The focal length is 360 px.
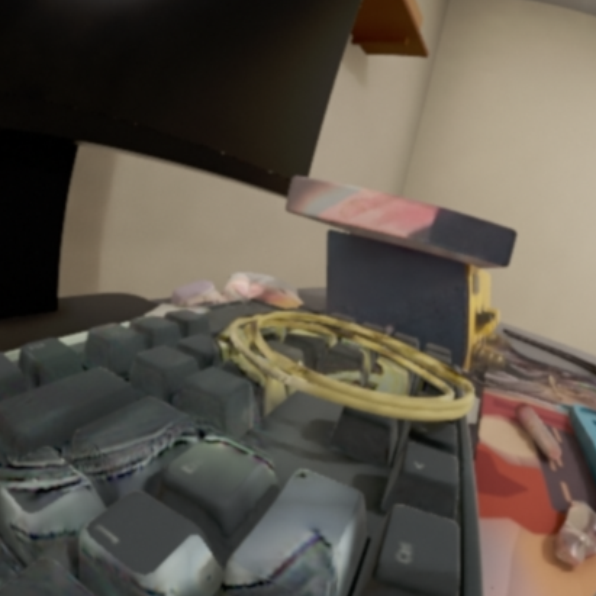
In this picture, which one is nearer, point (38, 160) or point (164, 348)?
point (164, 348)

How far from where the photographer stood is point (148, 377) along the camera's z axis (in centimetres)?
9.1

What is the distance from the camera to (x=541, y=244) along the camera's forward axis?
1.434m

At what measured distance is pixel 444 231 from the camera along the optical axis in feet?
0.571

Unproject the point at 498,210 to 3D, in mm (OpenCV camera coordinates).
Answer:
(965, -459, 1539)

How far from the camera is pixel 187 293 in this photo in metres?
0.290

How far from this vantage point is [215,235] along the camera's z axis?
774 millimetres

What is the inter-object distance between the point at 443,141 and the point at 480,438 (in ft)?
6.144

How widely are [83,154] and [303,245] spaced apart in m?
0.738

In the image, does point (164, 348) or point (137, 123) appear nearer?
point (164, 348)

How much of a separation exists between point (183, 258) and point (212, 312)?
1.821 ft

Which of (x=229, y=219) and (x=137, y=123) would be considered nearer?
(x=137, y=123)

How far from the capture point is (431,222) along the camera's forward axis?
176mm

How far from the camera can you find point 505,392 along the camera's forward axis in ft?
0.775

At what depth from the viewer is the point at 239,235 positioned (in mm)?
844

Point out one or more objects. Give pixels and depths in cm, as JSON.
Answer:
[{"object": "flat pinkish-grey box", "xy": [428, 224], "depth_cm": 17.6}]

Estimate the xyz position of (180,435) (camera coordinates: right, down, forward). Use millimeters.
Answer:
(-24, 27, 66)

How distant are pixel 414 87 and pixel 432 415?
6.057 feet
